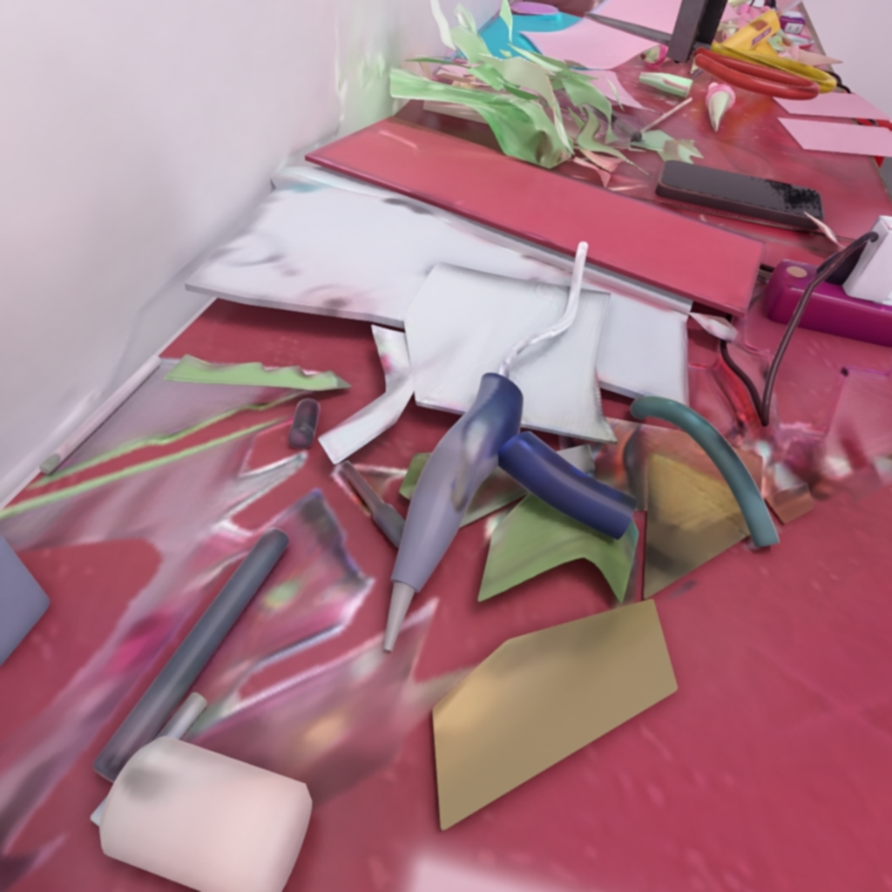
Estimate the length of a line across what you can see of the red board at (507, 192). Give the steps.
Physical size ≈ 40.1 cm
Edge pixels: (347, 135), (755, 280)
Size in pixels = sqrt((755 - 347)^2 + (280 - 135)^2) = 433 px
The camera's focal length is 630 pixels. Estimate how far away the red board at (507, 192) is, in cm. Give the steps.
Depth = focal length * physical size / size in pixels = 630 * 40.1 / 433 = 58.3 cm
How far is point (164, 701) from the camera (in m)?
0.259
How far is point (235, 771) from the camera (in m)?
0.223
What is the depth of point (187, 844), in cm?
20.5
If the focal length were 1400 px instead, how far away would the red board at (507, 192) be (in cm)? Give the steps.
Depth = focal length * physical size / size in pixels = 1400 * 40.1 / 433 = 129.7 cm
